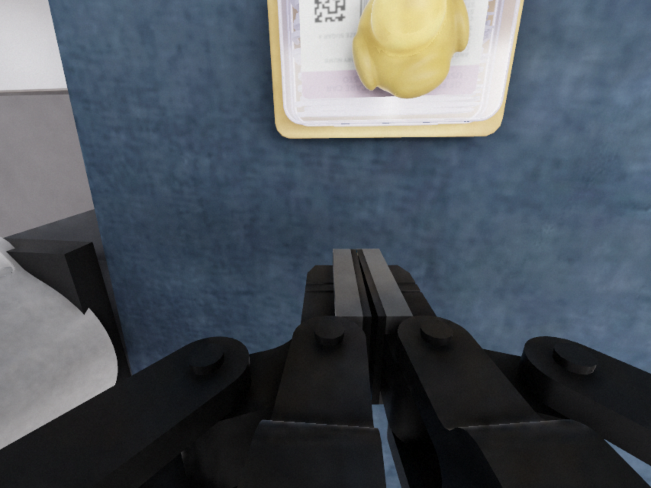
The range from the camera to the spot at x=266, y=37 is 17.1 centimetres.
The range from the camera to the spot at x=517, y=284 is 20.5 centimetres.
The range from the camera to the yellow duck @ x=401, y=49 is 9.7 centimetres.
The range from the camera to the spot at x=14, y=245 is 22.7 centimetres.
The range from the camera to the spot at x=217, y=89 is 18.3 centimetres.
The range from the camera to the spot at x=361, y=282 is 7.1 centimetres.
